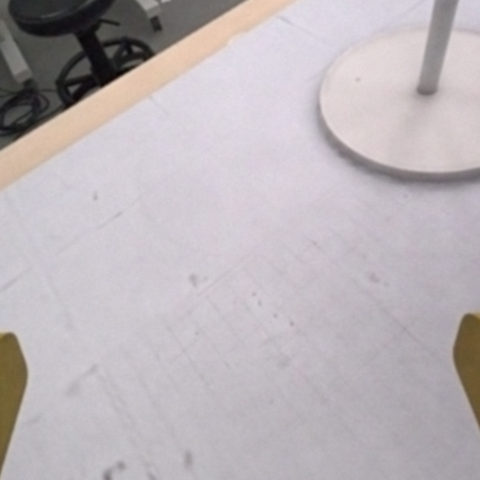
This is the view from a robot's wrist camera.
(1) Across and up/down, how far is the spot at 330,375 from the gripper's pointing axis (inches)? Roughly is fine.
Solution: Right: 3in / down: 7in
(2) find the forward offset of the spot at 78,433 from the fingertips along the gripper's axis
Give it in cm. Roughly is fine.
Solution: 14cm
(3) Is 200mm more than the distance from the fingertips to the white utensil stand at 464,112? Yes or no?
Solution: No
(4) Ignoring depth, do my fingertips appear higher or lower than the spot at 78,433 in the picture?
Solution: Higher
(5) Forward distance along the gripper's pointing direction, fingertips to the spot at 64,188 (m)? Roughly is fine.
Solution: 0.37m
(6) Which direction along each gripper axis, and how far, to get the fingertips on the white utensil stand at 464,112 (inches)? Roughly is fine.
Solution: Right: 9in / down: 2in / forward: 13in
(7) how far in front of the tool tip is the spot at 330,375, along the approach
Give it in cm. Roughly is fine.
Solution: 15cm
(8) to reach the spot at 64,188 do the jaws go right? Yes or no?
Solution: No
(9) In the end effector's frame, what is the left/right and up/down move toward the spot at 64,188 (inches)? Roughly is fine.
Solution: Left: 7in / down: 6in
